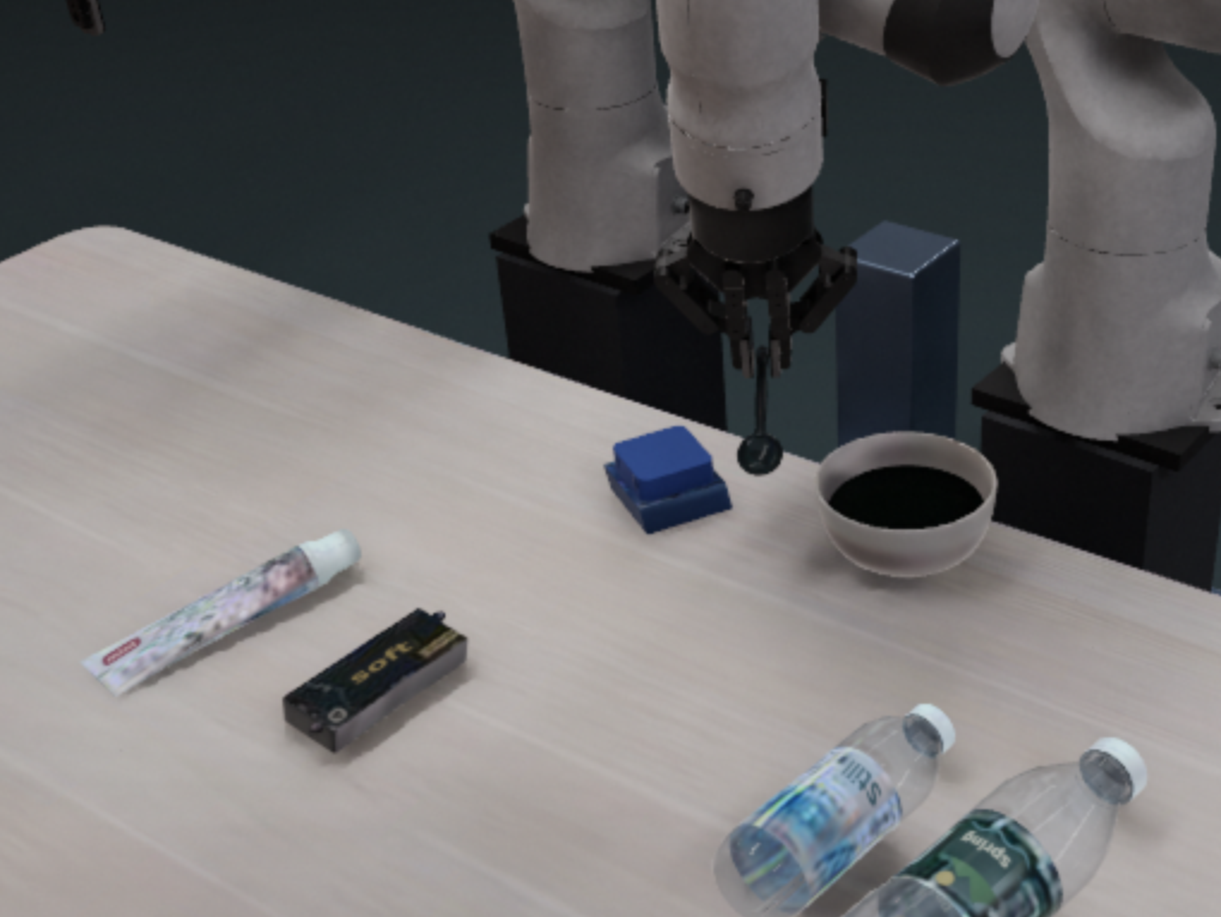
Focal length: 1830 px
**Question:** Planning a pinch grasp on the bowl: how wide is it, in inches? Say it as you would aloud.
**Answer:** four inches

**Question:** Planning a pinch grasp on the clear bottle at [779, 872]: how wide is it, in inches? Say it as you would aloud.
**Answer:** two inches

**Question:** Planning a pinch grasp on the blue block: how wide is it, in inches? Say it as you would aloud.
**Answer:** three inches

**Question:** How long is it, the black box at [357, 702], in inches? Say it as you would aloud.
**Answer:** four inches

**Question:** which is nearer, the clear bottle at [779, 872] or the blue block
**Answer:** the clear bottle

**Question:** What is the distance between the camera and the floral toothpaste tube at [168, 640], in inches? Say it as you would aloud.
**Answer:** forty-six inches

